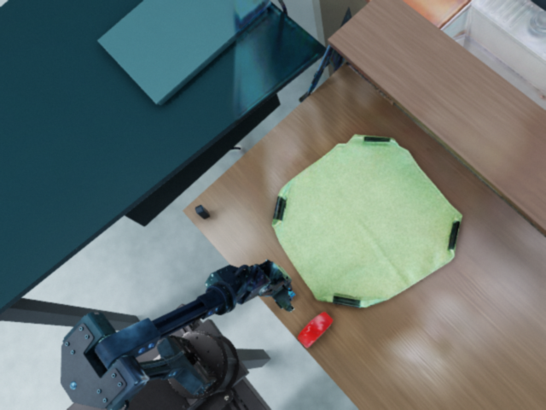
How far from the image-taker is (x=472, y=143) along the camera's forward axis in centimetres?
82.2

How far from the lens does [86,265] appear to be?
72.36 inches

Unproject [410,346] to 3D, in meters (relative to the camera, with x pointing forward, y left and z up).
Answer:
(0.867, -0.244, -0.250)

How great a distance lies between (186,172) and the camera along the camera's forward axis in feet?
3.98

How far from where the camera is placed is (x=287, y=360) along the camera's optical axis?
5.284 ft

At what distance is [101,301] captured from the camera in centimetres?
178.5

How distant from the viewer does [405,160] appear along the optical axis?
0.96m

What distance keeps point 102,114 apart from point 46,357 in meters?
1.09

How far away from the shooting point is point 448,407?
829mm

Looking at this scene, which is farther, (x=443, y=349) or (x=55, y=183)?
(x=55, y=183)

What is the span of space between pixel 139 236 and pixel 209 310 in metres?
1.26

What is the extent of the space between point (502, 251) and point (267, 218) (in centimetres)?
44.1

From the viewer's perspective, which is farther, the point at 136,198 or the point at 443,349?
the point at 136,198

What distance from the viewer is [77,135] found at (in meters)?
1.11

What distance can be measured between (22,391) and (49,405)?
0.398ft

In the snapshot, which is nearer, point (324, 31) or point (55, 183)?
point (55, 183)

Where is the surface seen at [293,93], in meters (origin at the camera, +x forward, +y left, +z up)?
(1.886, -0.080, 0.428)

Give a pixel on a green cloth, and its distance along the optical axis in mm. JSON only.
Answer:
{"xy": [373, 248], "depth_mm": 924}
